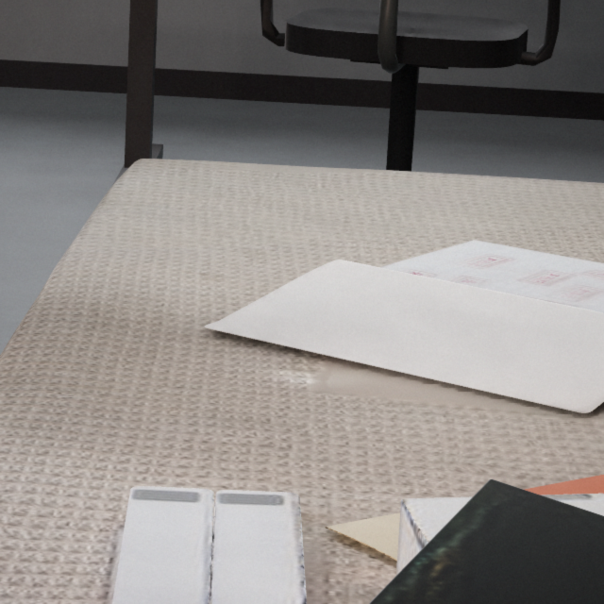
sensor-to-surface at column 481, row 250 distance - 1255 mm
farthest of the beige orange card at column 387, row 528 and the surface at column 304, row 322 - The surface at column 304, row 322
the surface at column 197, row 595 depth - 690 mm
